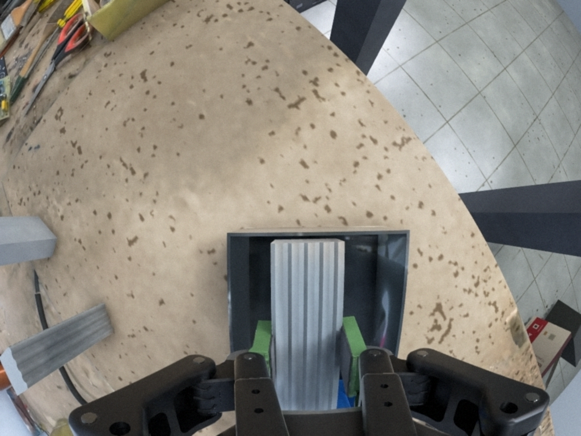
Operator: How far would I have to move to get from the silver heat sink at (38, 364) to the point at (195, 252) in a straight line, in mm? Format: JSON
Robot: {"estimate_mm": 146}
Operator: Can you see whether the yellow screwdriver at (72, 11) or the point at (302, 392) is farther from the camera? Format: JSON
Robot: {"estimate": "yellow screwdriver at (72, 11)"}
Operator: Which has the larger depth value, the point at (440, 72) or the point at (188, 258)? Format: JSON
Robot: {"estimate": "point at (440, 72)"}
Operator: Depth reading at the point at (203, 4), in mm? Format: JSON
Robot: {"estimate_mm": 193}
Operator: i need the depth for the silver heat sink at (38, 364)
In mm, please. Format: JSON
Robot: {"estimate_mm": 105}
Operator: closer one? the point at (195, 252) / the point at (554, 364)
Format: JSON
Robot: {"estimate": "point at (195, 252)"}
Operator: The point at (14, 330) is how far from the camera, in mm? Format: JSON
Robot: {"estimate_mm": 202}
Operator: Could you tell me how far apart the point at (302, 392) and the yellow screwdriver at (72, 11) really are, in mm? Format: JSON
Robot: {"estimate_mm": 434}
